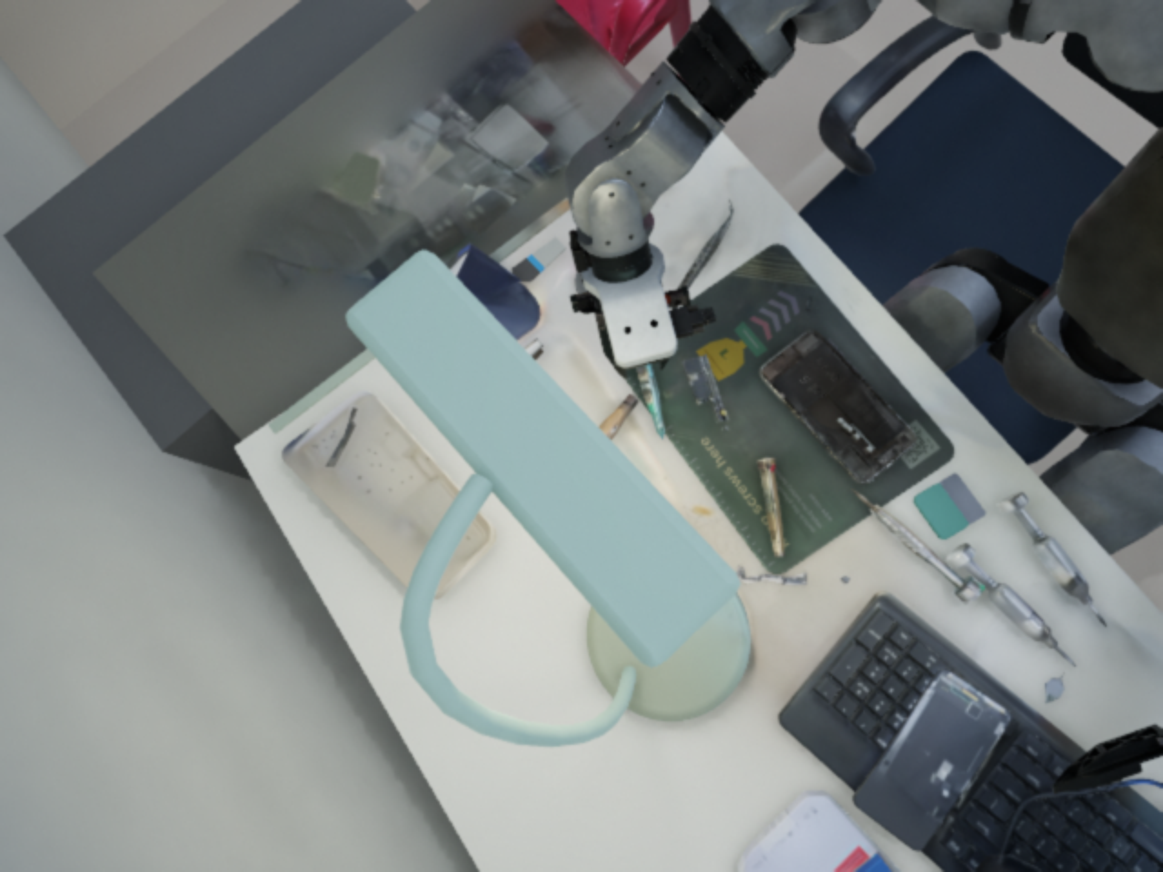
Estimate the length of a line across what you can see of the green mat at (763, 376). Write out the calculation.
True size ≈ 26.0 cm
Edge pixels: (701, 293), (867, 517)
Apparent size = √((867 - 701)² + (517 - 293)²) = 279 px
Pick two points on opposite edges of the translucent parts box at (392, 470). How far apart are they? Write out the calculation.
True size ≈ 10.1 cm
Edge pixels: (341, 521), (421, 443)
Apparent size = √((421 - 341)² + (521 - 443)²) = 112 px
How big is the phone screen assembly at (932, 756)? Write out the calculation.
True size ≈ 13.2 cm
Edge pixels: (884, 828), (978, 690)
Apparent size = √((978 - 884)² + (828 - 690)²) = 167 px
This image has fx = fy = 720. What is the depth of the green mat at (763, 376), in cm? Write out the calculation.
Distance from the camera = focal length · true size / apparent size = 720 · 26.0 / 279 = 67.1 cm
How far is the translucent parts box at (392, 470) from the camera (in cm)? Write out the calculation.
Distance from the camera = focal length · true size / apparent size = 720 · 10.1 / 112 = 64.9 cm
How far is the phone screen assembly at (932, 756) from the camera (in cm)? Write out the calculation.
Distance from the camera = focal length · true size / apparent size = 720 · 13.2 / 167 = 56.9 cm
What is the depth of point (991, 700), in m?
0.58
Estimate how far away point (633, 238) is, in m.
0.53
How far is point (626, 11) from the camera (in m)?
1.06
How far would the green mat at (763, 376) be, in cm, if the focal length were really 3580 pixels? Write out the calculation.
Distance from the camera = focal length · true size / apparent size = 3580 · 26.0 / 279 = 333.6 cm
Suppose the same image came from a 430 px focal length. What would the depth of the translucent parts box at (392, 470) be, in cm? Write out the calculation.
Distance from the camera = focal length · true size / apparent size = 430 · 10.1 / 112 = 38.8 cm
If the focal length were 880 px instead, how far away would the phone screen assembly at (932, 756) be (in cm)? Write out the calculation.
Distance from the camera = focal length · true size / apparent size = 880 · 13.2 / 167 = 69.6 cm
